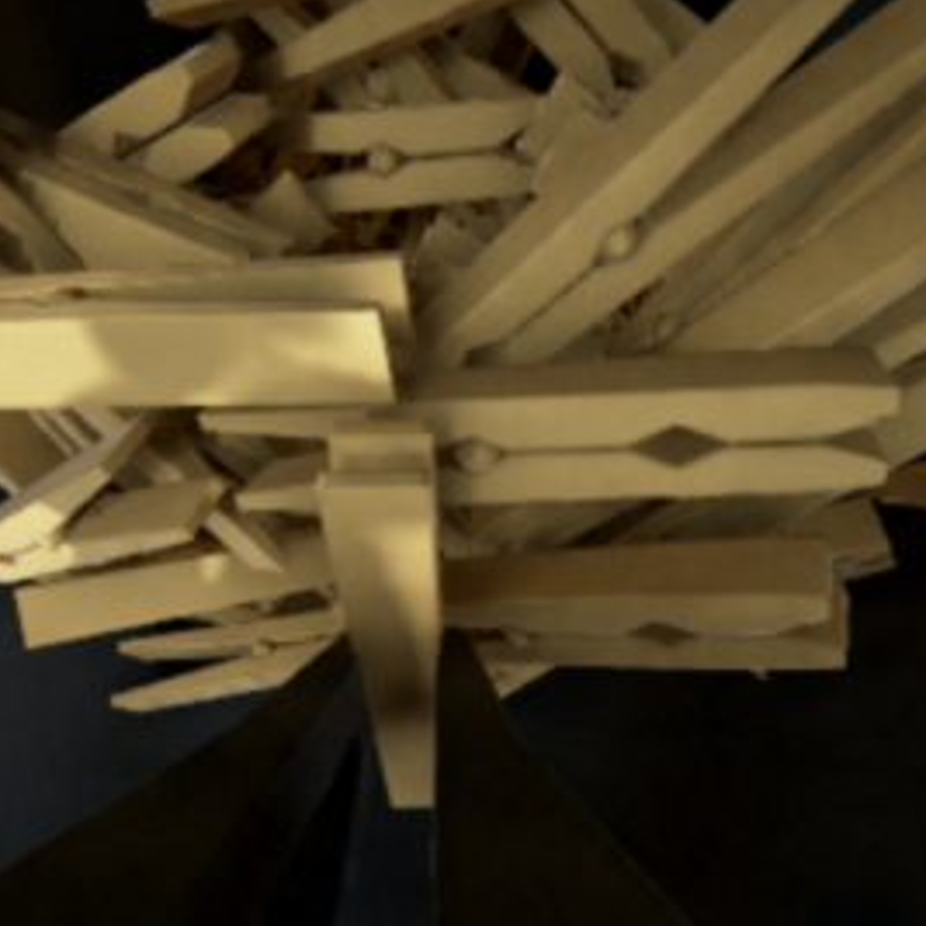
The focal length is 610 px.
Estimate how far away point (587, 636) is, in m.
0.083
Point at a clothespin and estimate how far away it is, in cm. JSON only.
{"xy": [383, 528], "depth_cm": 5.9}
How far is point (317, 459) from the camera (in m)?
0.088
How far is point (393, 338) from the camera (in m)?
0.073
